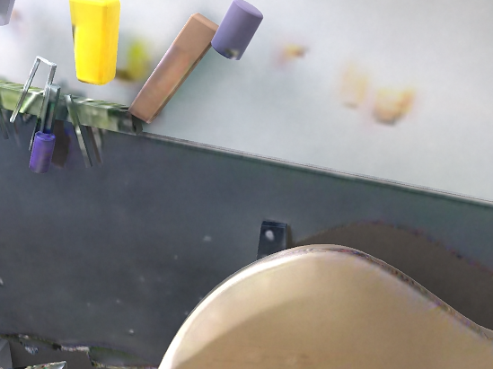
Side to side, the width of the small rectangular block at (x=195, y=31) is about 23 millimeters.
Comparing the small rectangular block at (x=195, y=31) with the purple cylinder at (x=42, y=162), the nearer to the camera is the small rectangular block.
